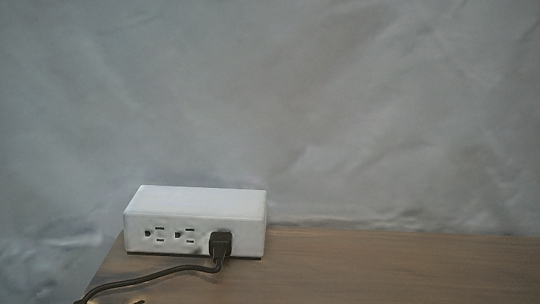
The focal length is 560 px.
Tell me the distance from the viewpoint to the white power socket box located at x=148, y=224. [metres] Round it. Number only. 0.55
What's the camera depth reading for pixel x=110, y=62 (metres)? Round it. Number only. 0.56
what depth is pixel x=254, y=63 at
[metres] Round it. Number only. 0.55
